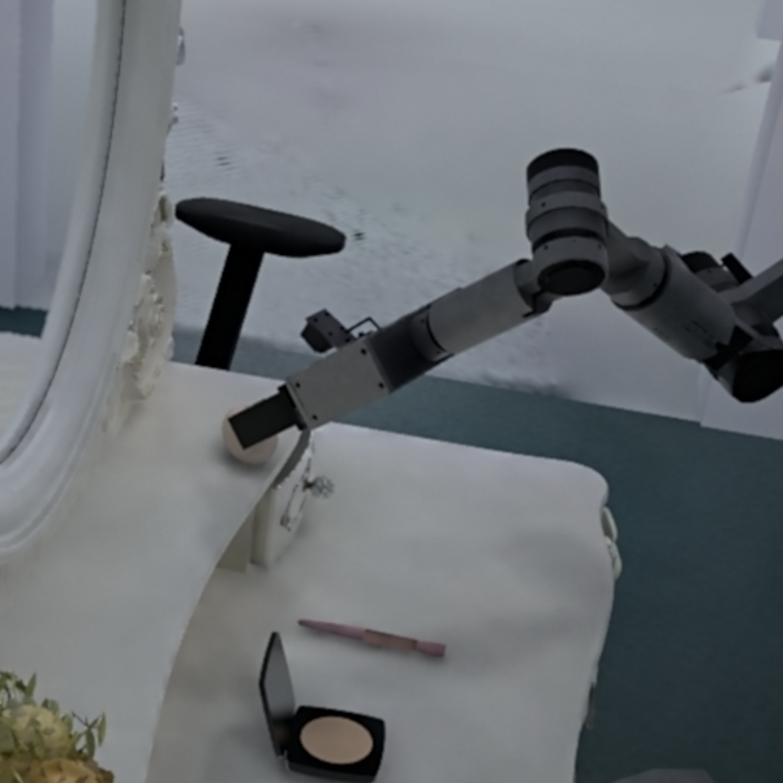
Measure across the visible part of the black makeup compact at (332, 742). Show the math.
Physical span ≈ 11.1 cm
Edge pixels: (258, 680), (376, 779)
Apparent span = √((376 - 258)² + (779 - 680)²) = 154 px
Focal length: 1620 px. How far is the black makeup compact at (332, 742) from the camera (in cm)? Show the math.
Distance = focal length × physical span / apparent span = 1620 × 11.1 / 154 = 116.8 cm
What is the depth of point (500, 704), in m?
1.23
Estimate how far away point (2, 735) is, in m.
0.67
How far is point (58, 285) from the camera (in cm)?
114.8
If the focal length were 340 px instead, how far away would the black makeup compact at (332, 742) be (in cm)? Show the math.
Distance = focal length × physical span / apparent span = 340 × 11.1 / 154 = 24.5 cm
